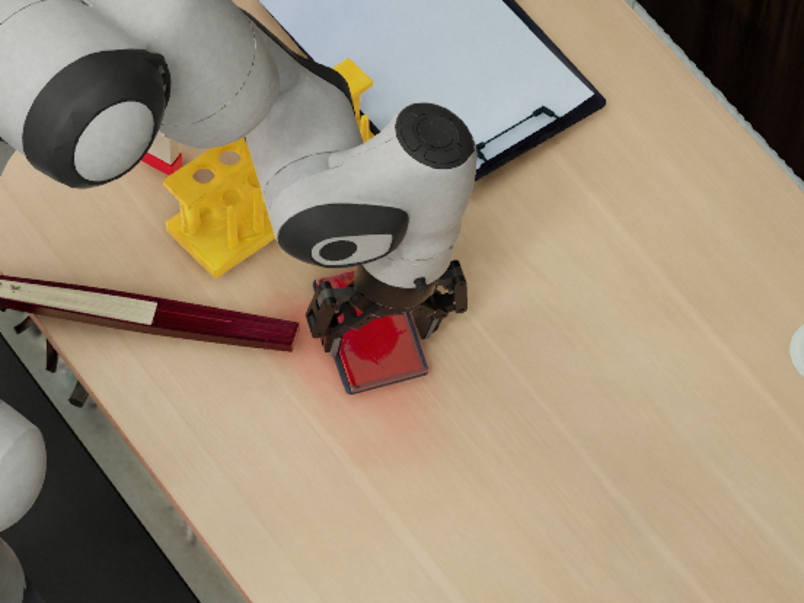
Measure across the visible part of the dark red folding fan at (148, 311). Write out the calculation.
True span: about 3.6 cm
Endpoints: (145, 333), (151, 295)
Span in pixels = sqrt((151 - 145)^2 + (333 - 295)^2) = 38 px
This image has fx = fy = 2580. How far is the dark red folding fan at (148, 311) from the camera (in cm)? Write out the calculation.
Distance from the camera = focal length * true span / span in pixels = 2580 * 3.6 / 38 = 244.4 cm
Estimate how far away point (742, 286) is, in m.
2.492
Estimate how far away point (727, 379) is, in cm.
244.1
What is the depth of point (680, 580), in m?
2.337
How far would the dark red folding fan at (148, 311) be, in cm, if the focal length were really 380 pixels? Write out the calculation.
Distance from the camera = focal length * true span / span in pixels = 380 * 3.6 / 38 = 36.0 cm
